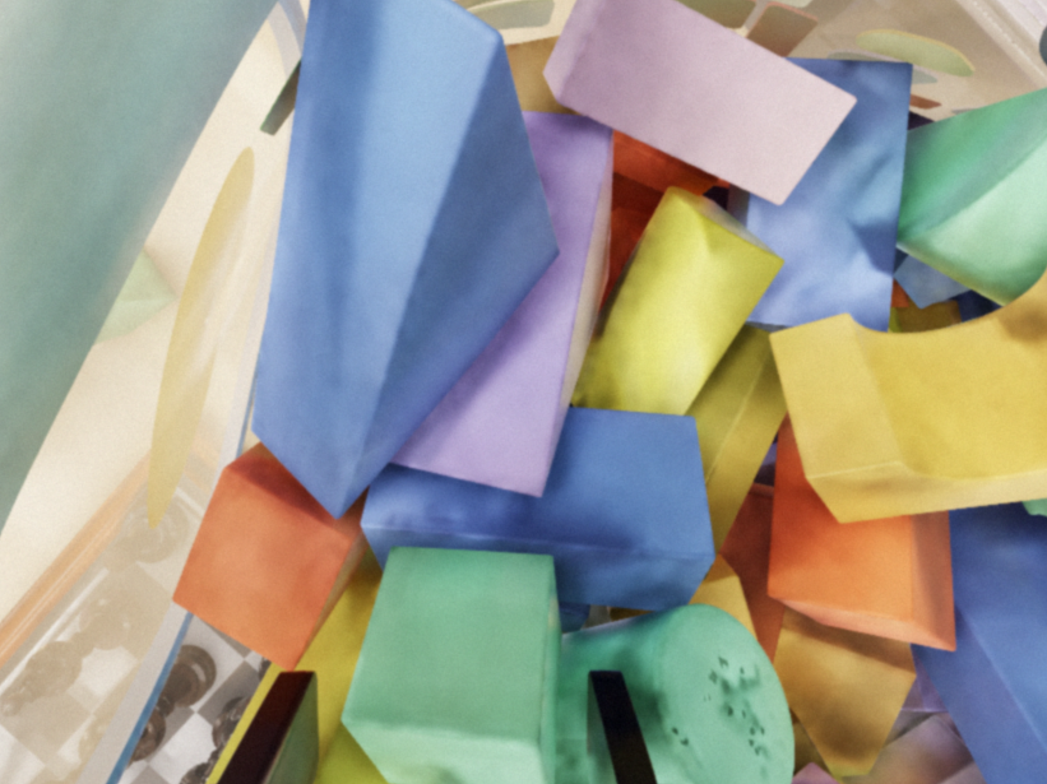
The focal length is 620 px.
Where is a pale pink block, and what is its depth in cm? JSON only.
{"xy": [763, 121], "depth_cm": 13.9}
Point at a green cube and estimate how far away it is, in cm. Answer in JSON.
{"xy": [445, 699], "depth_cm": 11.5}
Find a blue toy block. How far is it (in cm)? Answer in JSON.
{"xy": [454, 228], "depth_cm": 9.2}
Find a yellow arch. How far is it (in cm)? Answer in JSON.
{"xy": [1020, 408], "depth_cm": 13.3}
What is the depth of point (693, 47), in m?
0.131
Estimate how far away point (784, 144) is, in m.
0.142
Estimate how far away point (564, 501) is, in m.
0.136
